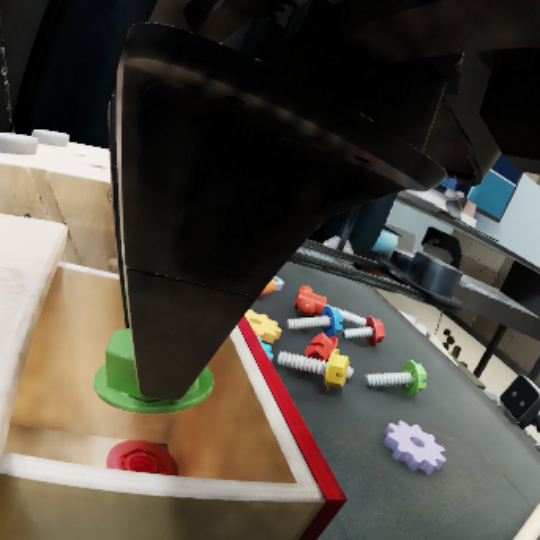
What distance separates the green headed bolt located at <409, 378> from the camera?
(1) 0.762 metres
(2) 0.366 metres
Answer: (2)
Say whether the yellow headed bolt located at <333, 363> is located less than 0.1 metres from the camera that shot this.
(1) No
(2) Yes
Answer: (1)
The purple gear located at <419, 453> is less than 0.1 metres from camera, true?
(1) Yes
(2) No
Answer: (2)
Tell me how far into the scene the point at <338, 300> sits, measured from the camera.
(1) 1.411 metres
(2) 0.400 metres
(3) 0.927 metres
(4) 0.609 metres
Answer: (4)
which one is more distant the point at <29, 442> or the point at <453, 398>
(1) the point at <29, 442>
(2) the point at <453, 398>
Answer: (2)
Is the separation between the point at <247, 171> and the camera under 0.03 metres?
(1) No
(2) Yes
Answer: (1)
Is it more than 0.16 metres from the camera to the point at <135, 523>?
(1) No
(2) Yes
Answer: (1)
